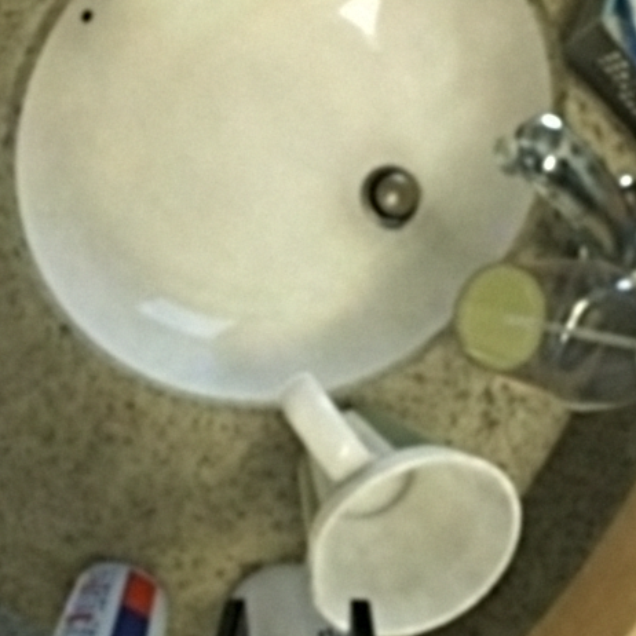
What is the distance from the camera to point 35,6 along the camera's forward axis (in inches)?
7.33

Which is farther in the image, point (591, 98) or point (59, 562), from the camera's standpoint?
point (591, 98)

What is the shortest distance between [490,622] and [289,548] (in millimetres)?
149

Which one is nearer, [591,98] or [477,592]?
[477,592]

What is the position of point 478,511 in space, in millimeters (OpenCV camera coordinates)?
(76, 91, 184)

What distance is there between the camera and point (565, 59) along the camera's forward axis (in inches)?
9.87

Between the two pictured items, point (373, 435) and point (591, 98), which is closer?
point (373, 435)

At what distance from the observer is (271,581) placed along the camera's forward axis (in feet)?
0.77

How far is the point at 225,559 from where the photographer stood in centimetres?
24.6

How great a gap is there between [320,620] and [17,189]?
0.30 meters

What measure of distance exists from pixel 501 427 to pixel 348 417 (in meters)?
0.12

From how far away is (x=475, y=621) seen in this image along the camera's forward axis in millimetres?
243

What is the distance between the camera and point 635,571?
6.59 inches

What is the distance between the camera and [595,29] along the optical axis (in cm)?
20.3

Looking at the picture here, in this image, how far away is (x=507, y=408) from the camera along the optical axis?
270 mm

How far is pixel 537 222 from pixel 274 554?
274mm

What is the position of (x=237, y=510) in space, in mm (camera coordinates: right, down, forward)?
(-48, 115, 244)

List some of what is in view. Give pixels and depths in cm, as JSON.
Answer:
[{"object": "grey tray", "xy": [592, 10], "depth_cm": 21.7}, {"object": "clear soap pump bottle", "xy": [594, 318], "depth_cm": 14.7}, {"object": "mug", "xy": [383, 499], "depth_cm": 25.0}]
